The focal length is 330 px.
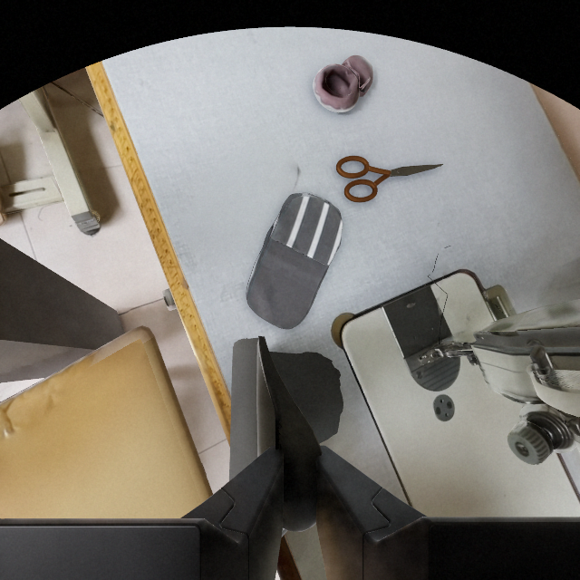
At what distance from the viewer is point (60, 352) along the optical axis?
510mm

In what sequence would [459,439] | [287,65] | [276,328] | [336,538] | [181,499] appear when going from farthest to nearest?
[181,499] → [287,65] → [459,439] → [276,328] → [336,538]

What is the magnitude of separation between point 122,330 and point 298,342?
83.2cm

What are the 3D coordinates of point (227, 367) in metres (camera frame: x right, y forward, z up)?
(-0.055, 0.289, -0.068)

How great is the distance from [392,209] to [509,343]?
0.20 metres

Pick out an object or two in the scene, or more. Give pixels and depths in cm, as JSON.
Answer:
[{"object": "orange handled scissors", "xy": [411, 170], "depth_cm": 38.2}, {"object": "sewing machine slide plate", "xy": [412, 332], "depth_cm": 34.5}, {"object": "mauve booties", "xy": [333, 78], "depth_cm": 37.9}, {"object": "sewing machine tension knob", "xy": [539, 443], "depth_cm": 19.7}]

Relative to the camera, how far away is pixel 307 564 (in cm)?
27.4

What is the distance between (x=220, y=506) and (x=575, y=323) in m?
0.22

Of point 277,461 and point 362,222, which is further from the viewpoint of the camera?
point 362,222

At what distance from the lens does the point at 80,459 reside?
18.41 inches

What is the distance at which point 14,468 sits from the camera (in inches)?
17.52

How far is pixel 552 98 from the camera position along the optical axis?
634mm

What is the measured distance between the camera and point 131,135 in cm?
30.9

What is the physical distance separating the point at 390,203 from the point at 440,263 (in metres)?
0.09

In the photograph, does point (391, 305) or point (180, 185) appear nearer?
point (180, 185)

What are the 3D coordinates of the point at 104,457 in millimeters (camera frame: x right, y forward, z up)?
(-270, 478, -244)

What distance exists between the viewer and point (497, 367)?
245 millimetres

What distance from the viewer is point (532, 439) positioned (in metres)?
0.20
